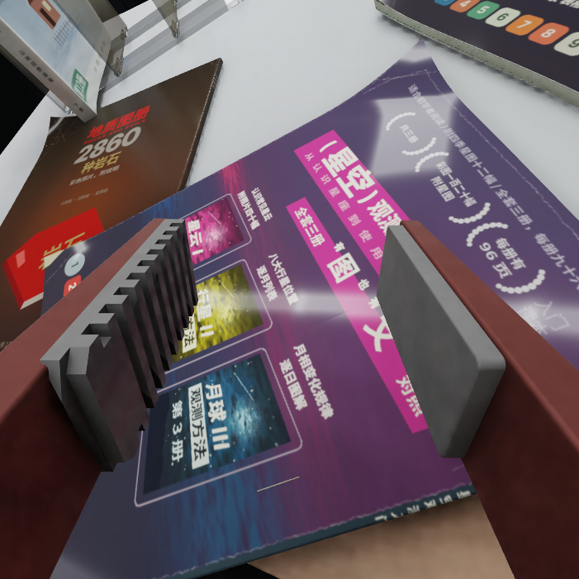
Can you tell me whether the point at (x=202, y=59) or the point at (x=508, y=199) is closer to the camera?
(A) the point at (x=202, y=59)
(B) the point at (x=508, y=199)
(B) the point at (x=508, y=199)
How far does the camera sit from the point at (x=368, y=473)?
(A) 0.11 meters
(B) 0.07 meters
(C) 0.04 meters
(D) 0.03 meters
(A) 0.11 meters
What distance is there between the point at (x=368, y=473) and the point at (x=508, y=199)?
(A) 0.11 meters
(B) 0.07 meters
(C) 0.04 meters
(A) 0.11 meters
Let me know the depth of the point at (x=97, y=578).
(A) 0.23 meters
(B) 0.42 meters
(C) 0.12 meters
(C) 0.12 meters
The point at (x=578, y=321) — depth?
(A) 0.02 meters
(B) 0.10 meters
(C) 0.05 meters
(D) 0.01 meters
(B) 0.10 meters
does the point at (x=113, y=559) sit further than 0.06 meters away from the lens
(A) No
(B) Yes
(B) Yes
